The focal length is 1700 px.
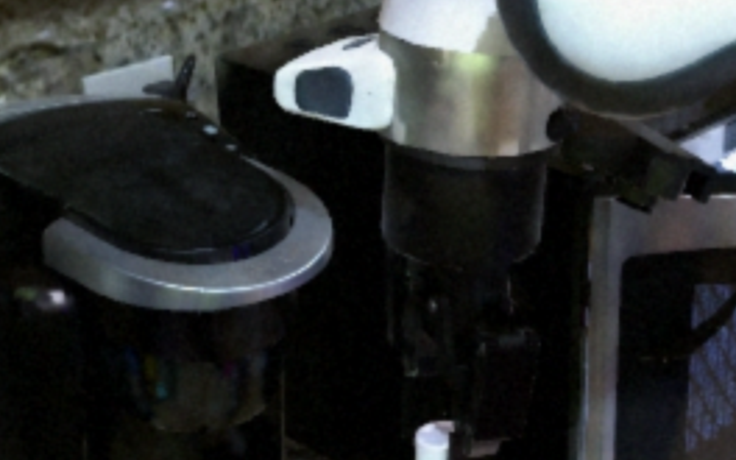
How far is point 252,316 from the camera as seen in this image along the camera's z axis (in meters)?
0.854

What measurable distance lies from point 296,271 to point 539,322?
0.194m

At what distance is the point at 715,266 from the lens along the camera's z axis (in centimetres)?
91.1

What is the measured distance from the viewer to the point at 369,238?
1.056 m

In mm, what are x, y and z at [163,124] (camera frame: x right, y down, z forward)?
(-112, -58, 948)

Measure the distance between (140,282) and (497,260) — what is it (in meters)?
0.173

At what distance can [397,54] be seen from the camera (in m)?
0.743

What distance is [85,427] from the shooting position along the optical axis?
89.9 cm

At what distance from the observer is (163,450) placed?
3.234ft

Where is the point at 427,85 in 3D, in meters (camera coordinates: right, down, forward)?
(0.026, -0.062, 0.735)

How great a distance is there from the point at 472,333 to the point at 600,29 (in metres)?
0.210

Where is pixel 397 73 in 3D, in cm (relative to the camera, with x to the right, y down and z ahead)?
(1.3, -6.8, 74.5)

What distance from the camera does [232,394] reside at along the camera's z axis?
0.874 m

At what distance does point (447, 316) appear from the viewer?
0.789 metres

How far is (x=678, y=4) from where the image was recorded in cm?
60.0
